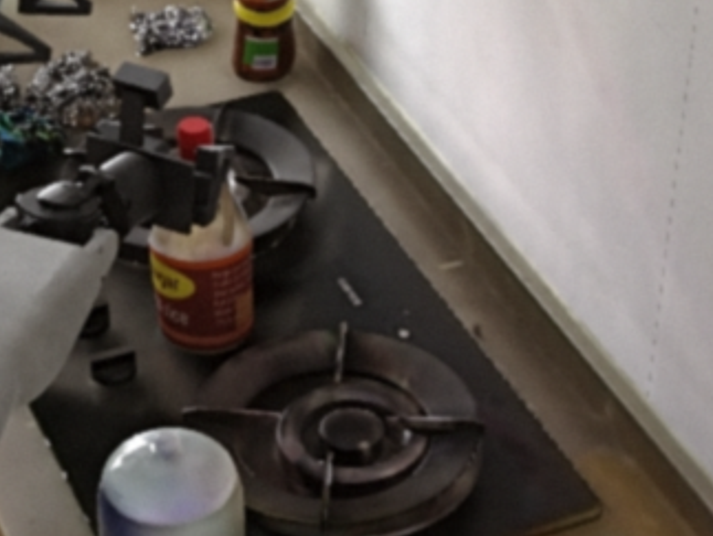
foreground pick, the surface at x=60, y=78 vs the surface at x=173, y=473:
the surface at x=173, y=473
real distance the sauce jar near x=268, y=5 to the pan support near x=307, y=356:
0.53 metres
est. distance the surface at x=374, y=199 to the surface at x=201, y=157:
0.42 metres
